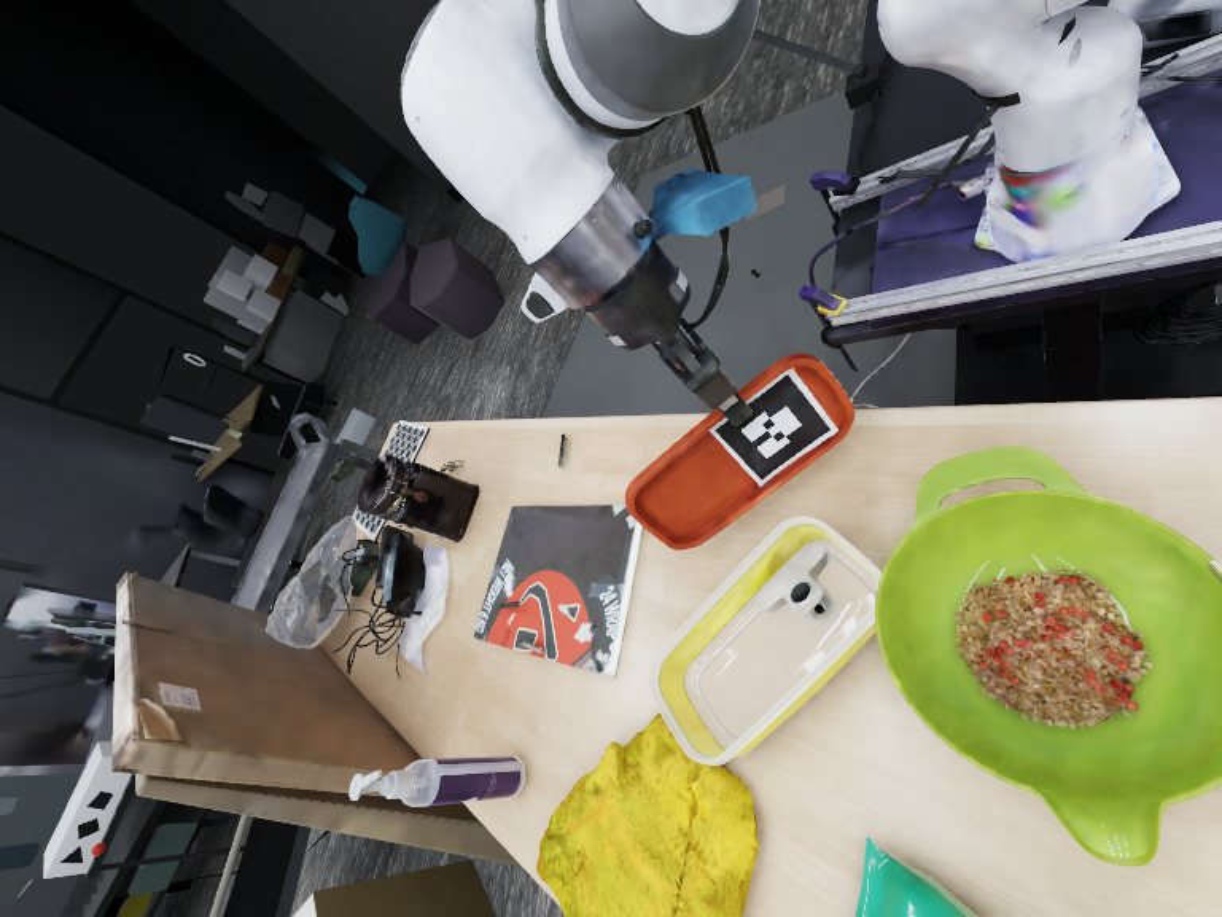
Is the black jar at <441, 516> small enough across to fit a 0.05 meters opening? Return JSON.

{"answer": false}

In this image, which is closer: the green bowl at <1090, 780> or the brown cardboard box at <186, 664>? Return JSON.

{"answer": "green bowl"}

The grey flat package or the black jar at <441, 516>: which one is farther away from the camera? Return JSON.

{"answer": "black jar"}

